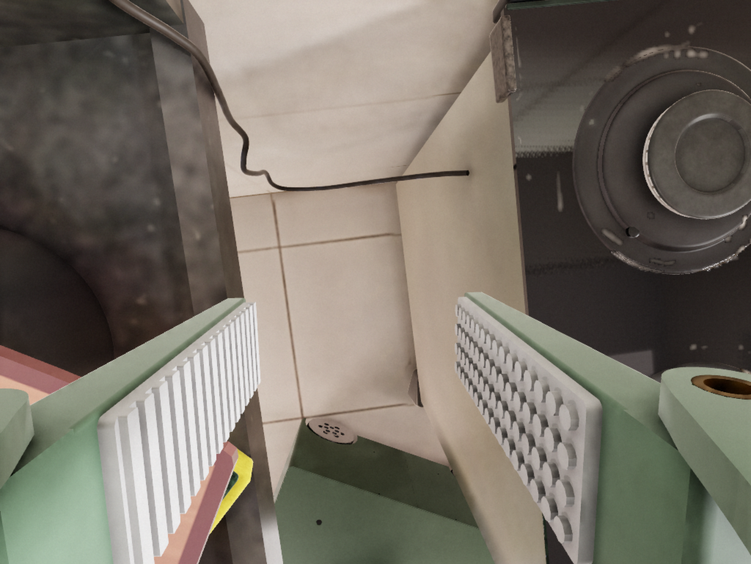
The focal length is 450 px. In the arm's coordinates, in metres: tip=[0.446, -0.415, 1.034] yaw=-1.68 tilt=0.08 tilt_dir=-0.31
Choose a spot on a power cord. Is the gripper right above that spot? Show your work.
Power cord: pixel (164, 30)
Going straight down, the gripper lands at: (351, 256)
Gap right in the picture ≈ -0.101 m
Gap up in the picture ≈ 0.146 m
Picture right, in the arm's axes = (cos(yaw), sin(yaw)) = (cos(-1.68), sin(-1.68)) = (-0.109, -0.994)
Picture up, in the arm's axes = (-sin(yaw), cos(yaw)) = (0.994, -0.109)
Move = gap right × picture right + gap up × picture up = -0.101 × (-0.109, -0.994) + 0.146 × (0.994, -0.109) = (0.156, 0.084) m
Target = tip + move = (0.446, -0.415) + (0.156, 0.084) = (0.602, -0.331) m
Length of the move = √(0.156² + 0.084²) = 0.177 m
Lined up (within 0.02 m)? 0.177 ≥ 0.02, so no
